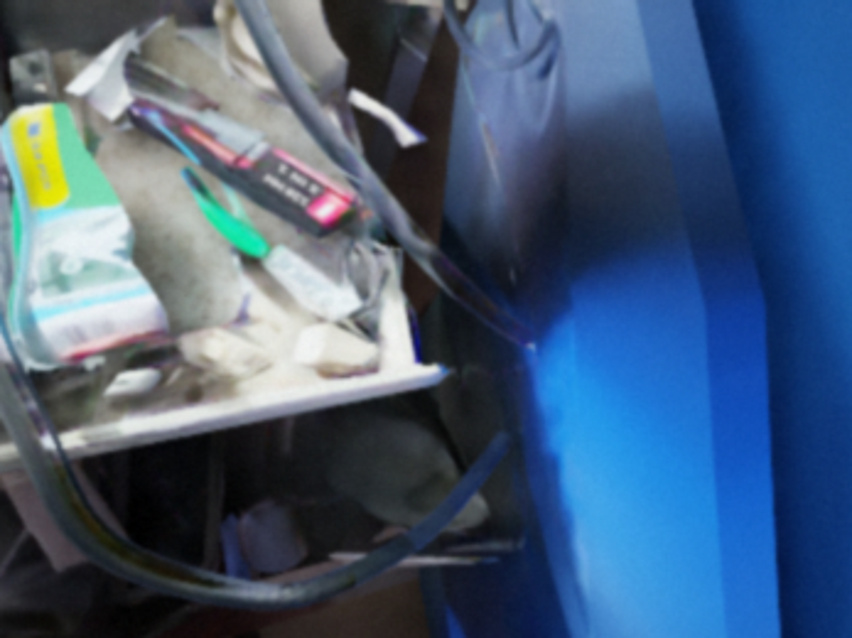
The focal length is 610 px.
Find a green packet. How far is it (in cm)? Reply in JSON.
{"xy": [84, 244], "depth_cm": 22.6}
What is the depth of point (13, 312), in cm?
22.8
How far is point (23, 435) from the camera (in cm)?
21.5
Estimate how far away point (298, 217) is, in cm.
28.2
